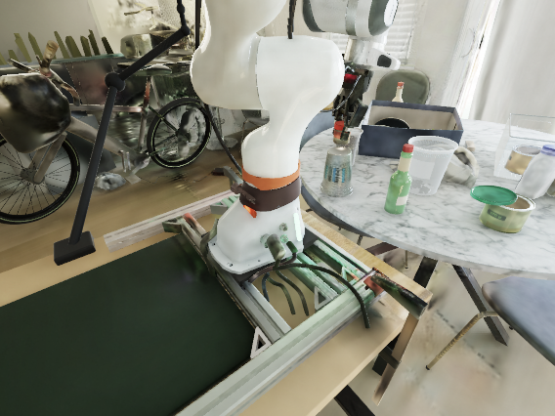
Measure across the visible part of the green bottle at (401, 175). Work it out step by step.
Real size: about 15.7 cm
Endpoints: (392, 213), (407, 153)
Size in pixels = sqrt((407 - 392)^2 + (213 - 153)^2) = 62 px
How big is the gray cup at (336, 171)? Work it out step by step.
Real size: about 14.5 cm
Endpoints: (336, 146), (336, 198)
Size in pixels = 198 - 146 = 52 px
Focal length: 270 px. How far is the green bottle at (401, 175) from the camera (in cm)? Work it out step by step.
Distance from the camera = focal length * real size / size in pixels = 270 * 15.7 / 62 = 68.4 cm
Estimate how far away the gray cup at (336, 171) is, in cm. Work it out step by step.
Distance from the camera = focal length * real size / size in pixels = 270 * 14.5 / 52 = 75.3 cm
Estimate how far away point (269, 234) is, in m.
0.537
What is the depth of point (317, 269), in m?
0.513
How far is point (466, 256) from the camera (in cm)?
55.9
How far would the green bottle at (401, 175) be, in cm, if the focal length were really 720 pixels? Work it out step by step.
Distance from the camera = focal length * real size / size in pixels = 720 * 15.7 / 62 = 182.3 cm
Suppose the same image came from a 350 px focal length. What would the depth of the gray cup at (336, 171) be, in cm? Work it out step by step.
Distance from the camera = focal length * real size / size in pixels = 350 * 14.5 / 52 = 97.6 cm
